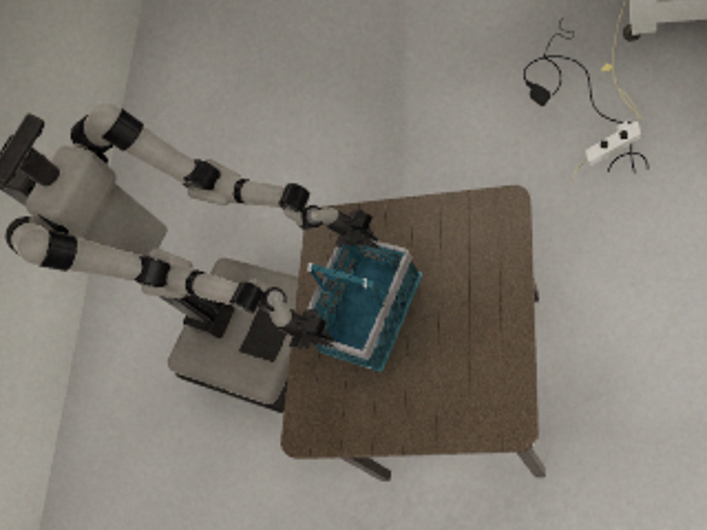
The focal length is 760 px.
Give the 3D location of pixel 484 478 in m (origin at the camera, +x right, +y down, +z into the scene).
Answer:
(0.435, 0.706, 2.484)

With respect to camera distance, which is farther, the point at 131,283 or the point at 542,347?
the point at 131,283

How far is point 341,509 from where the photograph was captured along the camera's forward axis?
261.3cm

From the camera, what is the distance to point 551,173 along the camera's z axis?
288.3cm

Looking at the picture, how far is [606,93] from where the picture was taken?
9.674ft

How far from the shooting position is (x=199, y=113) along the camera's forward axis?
3656 mm

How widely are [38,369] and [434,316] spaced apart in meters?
1.998

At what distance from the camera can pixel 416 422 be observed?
6.398ft

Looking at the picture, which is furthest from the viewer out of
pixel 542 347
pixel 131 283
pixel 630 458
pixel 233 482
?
pixel 131 283

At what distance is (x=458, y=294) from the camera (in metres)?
2.063

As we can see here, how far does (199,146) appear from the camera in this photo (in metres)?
3.565

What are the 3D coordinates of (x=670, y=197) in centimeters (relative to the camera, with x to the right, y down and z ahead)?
(115.1, -24.6, 267.0)

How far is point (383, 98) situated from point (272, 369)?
1.319 metres

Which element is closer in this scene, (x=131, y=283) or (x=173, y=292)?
(x=173, y=292)

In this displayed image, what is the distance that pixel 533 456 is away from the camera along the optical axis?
2178mm

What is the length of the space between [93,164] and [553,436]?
160.8 centimetres

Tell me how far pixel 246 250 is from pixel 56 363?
91.6 centimetres
